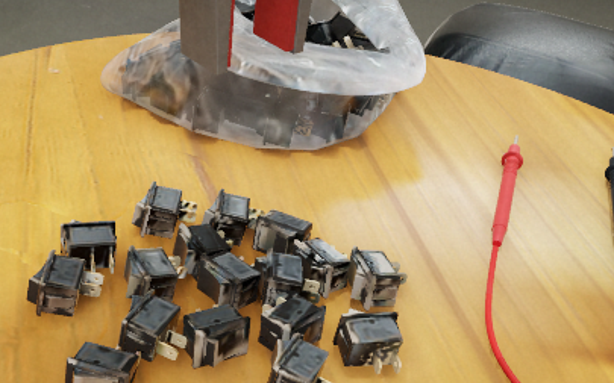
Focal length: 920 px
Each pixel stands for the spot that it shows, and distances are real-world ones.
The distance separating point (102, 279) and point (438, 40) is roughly 13 inches.
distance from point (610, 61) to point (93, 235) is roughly 15 inches
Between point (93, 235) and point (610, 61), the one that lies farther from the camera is point (610, 61).
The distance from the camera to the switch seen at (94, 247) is 13 inches.
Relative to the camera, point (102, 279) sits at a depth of 13 inches.
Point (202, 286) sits 13 inches from the camera.
